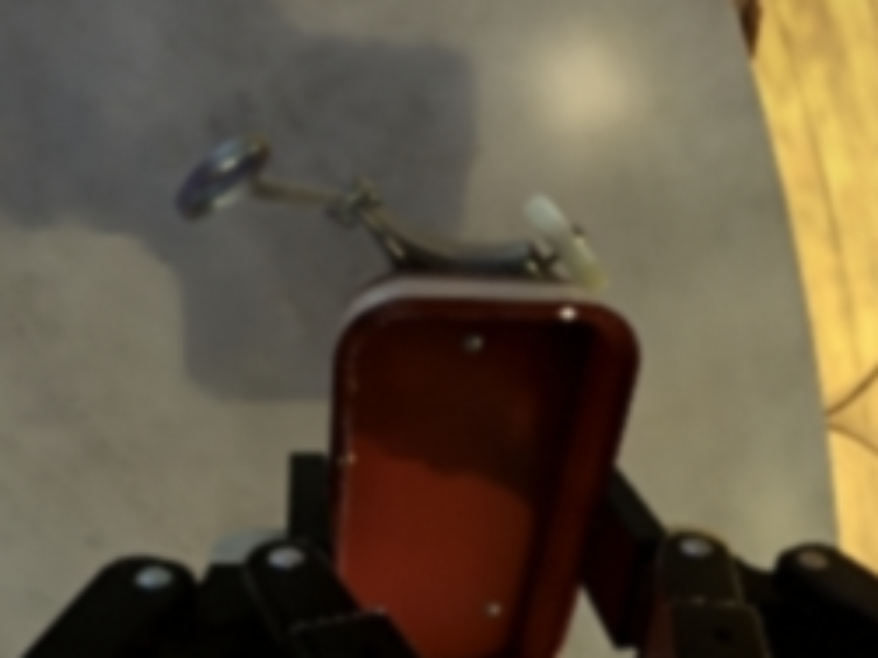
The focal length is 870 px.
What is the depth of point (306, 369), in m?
0.256
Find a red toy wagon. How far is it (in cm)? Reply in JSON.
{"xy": [519, 456], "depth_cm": 16.0}
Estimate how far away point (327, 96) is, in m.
0.215
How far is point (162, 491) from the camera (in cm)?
27.9
